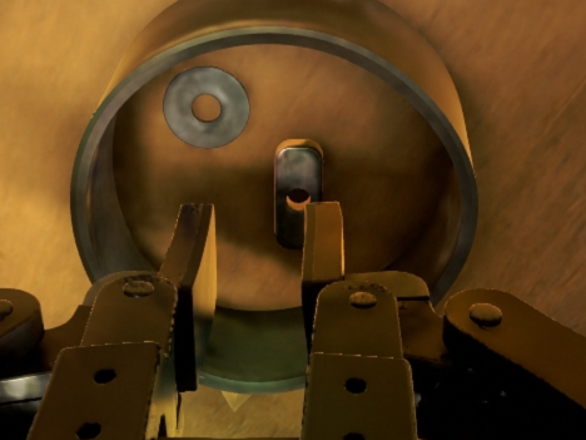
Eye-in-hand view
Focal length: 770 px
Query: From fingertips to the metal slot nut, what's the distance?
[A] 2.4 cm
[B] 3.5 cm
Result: A
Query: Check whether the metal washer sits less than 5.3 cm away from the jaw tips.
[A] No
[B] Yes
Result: B
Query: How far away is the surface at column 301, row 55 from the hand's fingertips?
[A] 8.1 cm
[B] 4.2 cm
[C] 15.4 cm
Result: B
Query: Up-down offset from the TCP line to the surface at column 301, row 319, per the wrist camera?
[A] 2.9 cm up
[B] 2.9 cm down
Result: B
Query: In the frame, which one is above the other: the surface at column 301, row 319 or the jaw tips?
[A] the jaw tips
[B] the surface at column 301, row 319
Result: A
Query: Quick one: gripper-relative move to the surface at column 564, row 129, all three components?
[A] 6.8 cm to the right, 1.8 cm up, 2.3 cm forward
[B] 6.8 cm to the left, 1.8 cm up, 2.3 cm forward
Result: A
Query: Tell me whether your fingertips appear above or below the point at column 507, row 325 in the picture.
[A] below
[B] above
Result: B
